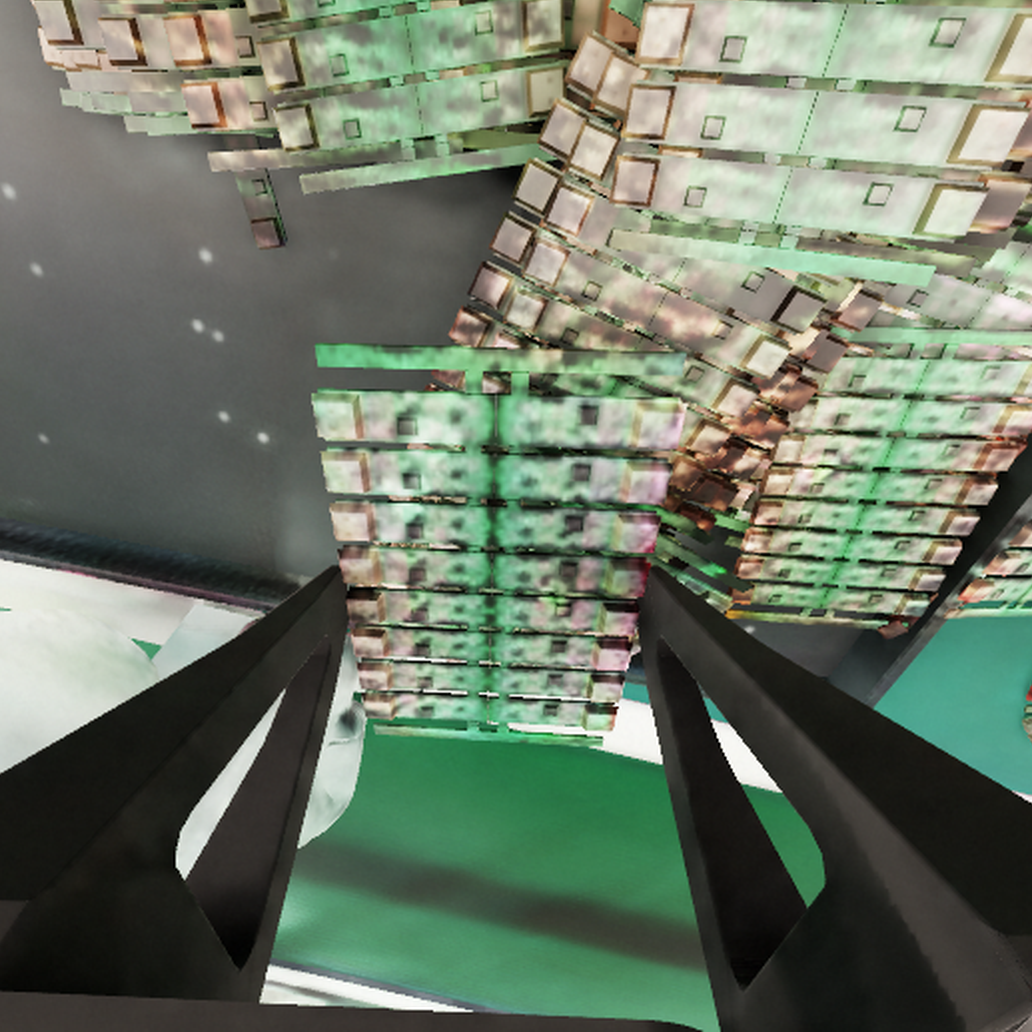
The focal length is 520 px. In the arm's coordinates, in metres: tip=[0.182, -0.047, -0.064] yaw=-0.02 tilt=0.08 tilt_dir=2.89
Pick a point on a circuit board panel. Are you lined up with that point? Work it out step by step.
Circuit board panel: pixel (454, 104)
Where the gripper would land: (500, 521)
Gap right in the image ≈ -0.016 m
Gap up in the image ≈ 0.094 m
Image right, in the arm's axes = (cos(yaw), sin(yaw)) = (cos(-0.02), sin(-0.02)) = (1.000, -0.020)
Image up, in the arm's axes = (-sin(yaw), cos(yaw)) = (0.020, 1.000)
Move = gap right · image right + gap up · image up = -0.016 · (1.000, -0.020) + 0.094 · (0.020, 1.000) = (-0.014, 0.094) m
New position = tip + move = (0.182, -0.047) + (-0.014, 0.094) = (0.168, 0.047) m
Distance to move = √((-0.014)² + 0.094²) = 0.095 m
Lined up (within 0.02 m)? 0.095 ≥ 0.02, so no
